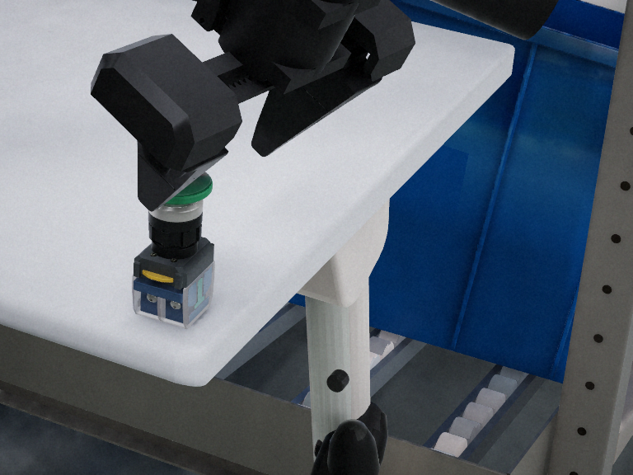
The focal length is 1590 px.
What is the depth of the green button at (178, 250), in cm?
88.3
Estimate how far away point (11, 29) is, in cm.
122.4
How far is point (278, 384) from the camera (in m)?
2.235
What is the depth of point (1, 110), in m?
1.096
